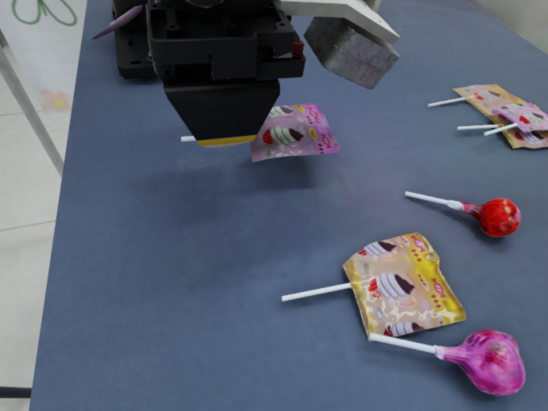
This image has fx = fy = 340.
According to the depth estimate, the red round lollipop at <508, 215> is 9.1 inches from the camera.
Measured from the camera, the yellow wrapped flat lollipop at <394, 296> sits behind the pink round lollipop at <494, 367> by 1.5 inches.
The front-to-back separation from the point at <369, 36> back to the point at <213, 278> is 1.3 inches.
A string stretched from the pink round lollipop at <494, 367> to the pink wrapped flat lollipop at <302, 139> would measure 6.6 inches.
